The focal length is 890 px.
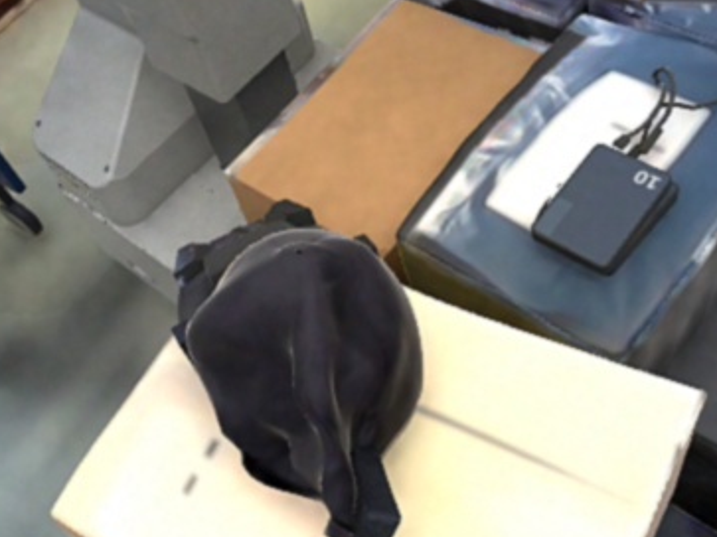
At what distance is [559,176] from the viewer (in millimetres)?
810

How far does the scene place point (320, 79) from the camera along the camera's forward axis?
1024 mm

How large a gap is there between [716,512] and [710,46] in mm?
465

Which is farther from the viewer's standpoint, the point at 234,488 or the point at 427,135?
the point at 427,135

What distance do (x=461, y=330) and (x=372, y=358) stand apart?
0.151 metres

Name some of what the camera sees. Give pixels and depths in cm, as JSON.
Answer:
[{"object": "power bank", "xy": [571, 228], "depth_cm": 74.8}, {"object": "dark cap", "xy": [326, 362], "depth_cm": 54.6}]

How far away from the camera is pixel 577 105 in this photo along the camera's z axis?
2.798 ft

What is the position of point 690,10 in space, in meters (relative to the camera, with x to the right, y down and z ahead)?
(0.334, -0.260, 0.917)

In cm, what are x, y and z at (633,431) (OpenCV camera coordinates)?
(19.2, 11.4, 63.6)

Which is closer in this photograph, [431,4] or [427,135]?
[427,135]

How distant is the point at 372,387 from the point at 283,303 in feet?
0.275

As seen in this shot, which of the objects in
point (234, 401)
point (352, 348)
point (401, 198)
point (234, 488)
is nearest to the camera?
point (352, 348)

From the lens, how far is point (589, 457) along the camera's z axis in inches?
24.92

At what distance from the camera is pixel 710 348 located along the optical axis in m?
0.879

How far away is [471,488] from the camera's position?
0.634 m

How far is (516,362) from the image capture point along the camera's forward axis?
0.681 meters

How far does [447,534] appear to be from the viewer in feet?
2.032

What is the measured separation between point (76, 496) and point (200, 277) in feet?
0.656
